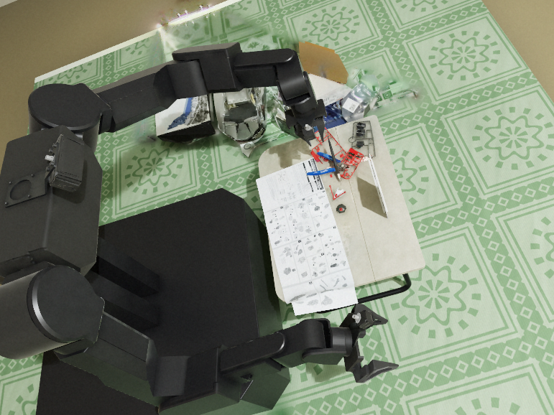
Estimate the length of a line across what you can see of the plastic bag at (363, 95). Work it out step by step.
Actual size ≈ 18.4 cm
Edge pixels: (344, 118), (377, 79)
Size in pixels = √((377 − 344)² + (118 − 79)²) = 51 px
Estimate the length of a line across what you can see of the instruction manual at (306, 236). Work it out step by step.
Actual size ≈ 18.5 cm
Edge pixels: (271, 246), (338, 229)
Size in pixels = √((338 − 271)² + (246 − 229)²) = 69 px
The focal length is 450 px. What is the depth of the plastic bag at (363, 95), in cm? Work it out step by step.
Distance = focal length × actual size ÷ size in pixels = 450 × 18.4 ÷ 51 = 162.4 cm
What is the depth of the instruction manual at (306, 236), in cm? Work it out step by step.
Distance = focal length × actual size ÷ size in pixels = 450 × 18.5 ÷ 69 = 120.7 cm
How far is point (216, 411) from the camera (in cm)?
108.6
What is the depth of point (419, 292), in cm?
129.2
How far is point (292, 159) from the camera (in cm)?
133.0
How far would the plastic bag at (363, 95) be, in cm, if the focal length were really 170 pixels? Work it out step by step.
Distance = focal length × actual size ÷ size in pixels = 170 × 18.4 ÷ 51 = 61.3 cm
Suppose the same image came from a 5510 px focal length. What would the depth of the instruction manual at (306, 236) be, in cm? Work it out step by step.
Distance = focal length × actual size ÷ size in pixels = 5510 × 18.5 ÷ 69 = 1477.3 cm
